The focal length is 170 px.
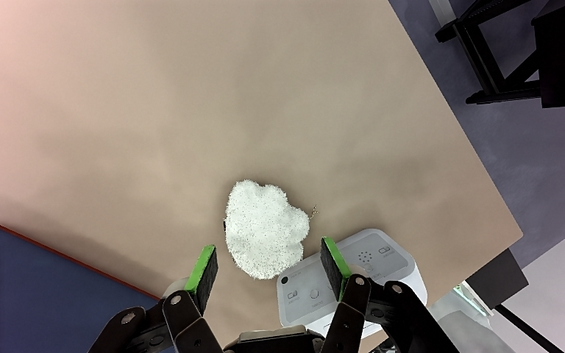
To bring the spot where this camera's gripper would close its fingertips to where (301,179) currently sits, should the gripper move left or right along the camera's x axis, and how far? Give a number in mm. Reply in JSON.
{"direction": "right", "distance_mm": 30}

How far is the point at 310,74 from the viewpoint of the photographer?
144 mm

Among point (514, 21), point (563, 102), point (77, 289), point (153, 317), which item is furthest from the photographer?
point (514, 21)

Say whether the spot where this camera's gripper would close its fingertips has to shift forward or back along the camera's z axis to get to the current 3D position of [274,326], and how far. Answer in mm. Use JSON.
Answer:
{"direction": "forward", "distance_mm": 82}

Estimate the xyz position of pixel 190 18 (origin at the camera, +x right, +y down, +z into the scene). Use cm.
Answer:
(-6.9, -11.8, 12.4)

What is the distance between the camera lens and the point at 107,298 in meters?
0.16

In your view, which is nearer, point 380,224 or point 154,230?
point 154,230

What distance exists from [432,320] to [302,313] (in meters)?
0.10

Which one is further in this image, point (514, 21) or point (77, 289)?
point (514, 21)

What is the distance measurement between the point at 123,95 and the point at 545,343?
1850 mm

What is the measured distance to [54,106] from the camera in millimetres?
130

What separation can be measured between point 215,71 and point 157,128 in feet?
0.23

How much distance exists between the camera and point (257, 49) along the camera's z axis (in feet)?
0.44

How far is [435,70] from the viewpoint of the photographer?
1015 mm

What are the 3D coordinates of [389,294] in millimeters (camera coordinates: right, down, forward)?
(57, 63, 89)

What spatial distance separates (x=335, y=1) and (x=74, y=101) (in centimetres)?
21.9

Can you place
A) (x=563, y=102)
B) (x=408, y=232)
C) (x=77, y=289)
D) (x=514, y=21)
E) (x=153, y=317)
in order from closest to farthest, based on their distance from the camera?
(x=153, y=317) < (x=77, y=289) < (x=408, y=232) < (x=563, y=102) < (x=514, y=21)

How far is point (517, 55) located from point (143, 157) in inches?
77.72

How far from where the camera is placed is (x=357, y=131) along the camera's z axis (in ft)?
0.54

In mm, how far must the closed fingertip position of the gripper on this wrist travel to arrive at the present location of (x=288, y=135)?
99

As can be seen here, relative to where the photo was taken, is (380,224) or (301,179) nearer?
(301,179)

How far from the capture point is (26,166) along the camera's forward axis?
0.461 ft

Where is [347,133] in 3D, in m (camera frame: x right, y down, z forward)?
(0.064, -0.042, 0.163)

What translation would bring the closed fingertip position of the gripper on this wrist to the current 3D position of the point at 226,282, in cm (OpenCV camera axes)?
(-5.7, 6.8, 5.0)

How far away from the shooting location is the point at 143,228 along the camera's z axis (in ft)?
0.55

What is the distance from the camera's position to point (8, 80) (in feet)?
0.40

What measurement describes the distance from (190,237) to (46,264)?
12.2 centimetres
